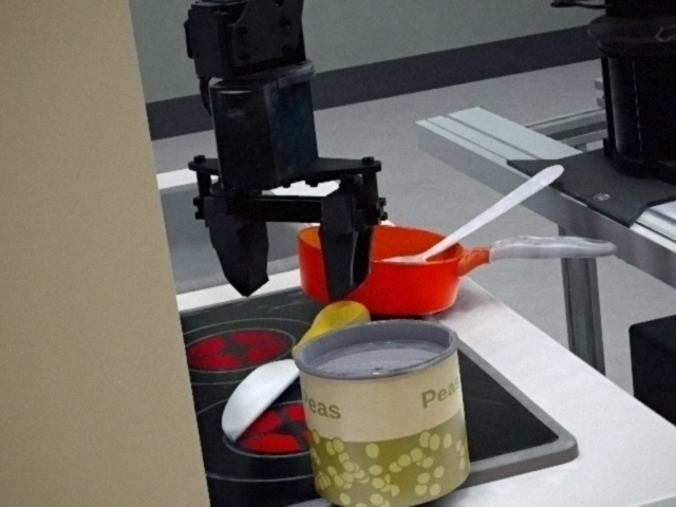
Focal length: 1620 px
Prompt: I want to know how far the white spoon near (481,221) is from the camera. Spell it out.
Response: eighty-seven centimetres

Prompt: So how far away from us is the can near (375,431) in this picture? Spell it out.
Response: sixty-one centimetres

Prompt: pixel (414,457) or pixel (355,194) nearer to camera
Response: pixel (414,457)

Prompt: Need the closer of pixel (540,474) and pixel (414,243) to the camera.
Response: pixel (540,474)

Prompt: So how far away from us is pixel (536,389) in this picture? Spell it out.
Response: seventy-three centimetres

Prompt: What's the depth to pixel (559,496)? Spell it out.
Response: sixty-three centimetres

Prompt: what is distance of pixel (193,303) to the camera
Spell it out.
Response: ninety-one centimetres

